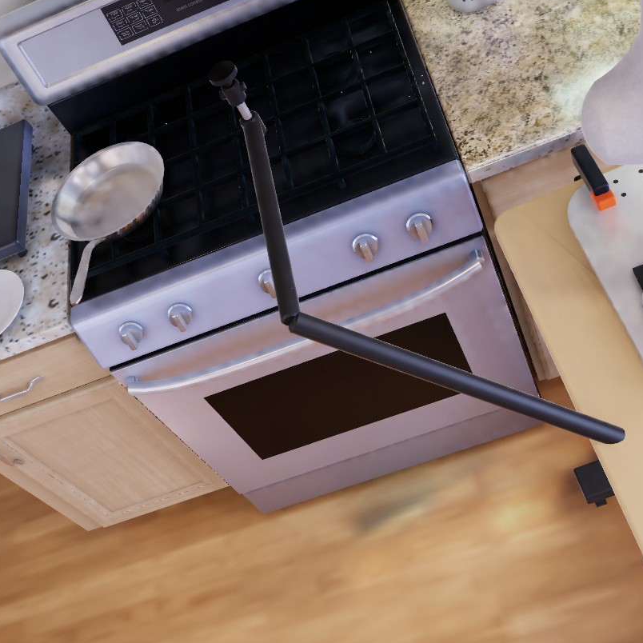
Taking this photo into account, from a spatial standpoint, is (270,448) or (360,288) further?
(270,448)

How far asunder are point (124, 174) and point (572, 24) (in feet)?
2.897

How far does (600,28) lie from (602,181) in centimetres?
40.2

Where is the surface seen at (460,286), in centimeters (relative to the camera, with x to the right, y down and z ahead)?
(26.0, -6.5, 170.6)

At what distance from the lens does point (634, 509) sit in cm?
111.8

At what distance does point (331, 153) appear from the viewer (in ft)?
5.280

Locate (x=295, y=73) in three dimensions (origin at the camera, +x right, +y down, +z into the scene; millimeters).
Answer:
(-51, -482, 1771)

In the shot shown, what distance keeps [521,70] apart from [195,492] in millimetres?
1284

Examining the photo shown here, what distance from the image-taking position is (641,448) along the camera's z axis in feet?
3.798

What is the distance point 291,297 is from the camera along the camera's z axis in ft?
3.522

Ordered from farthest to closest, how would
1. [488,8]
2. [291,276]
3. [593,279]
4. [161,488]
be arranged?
[161,488], [488,8], [593,279], [291,276]

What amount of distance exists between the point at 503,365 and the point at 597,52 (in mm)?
675

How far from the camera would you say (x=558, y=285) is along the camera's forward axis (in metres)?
1.337

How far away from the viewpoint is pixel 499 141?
1.542 metres

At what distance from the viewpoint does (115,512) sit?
2305 mm

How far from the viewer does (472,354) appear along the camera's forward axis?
188.8cm

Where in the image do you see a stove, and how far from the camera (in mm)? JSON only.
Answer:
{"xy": [364, 132], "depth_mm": 1637}

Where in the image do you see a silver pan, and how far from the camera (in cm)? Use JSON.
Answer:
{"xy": [129, 178], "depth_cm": 177.0}

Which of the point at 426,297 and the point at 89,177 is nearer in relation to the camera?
the point at 426,297
